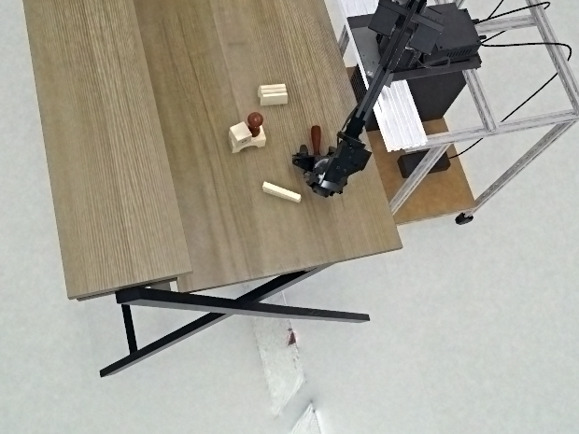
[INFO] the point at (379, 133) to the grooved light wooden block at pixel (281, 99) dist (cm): 71.0
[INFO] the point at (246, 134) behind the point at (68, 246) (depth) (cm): 18.5
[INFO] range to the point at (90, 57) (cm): 109.5
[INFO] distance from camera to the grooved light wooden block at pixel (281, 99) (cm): 124.8
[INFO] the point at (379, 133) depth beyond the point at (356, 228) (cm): 70.4
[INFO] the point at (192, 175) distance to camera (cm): 119.1
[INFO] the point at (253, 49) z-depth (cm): 130.0
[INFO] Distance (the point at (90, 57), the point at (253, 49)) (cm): 33.6
